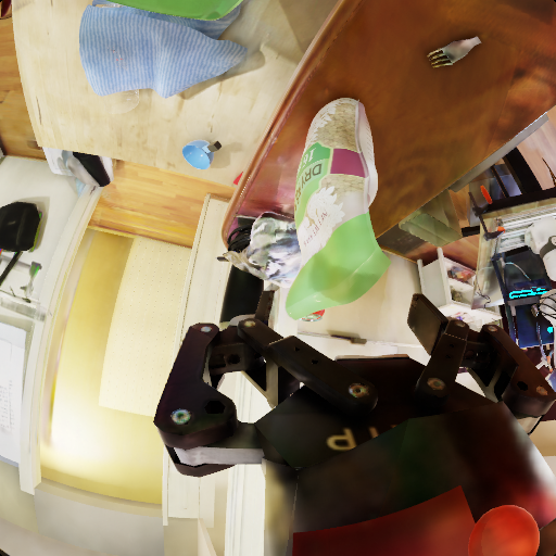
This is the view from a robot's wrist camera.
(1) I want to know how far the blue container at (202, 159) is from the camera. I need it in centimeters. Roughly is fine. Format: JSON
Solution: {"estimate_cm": 51}
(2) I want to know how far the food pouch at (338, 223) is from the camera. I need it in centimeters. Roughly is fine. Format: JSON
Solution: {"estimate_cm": 17}
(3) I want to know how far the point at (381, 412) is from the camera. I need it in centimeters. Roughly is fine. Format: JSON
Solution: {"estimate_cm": 7}
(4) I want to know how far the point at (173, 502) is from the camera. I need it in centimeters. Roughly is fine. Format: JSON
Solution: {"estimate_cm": 109}
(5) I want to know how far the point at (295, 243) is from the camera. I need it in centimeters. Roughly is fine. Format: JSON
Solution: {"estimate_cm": 43}
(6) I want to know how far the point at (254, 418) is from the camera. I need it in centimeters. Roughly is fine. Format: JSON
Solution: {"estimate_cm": 63}
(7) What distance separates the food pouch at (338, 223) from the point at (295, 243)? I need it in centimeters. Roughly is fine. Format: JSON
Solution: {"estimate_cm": 26}
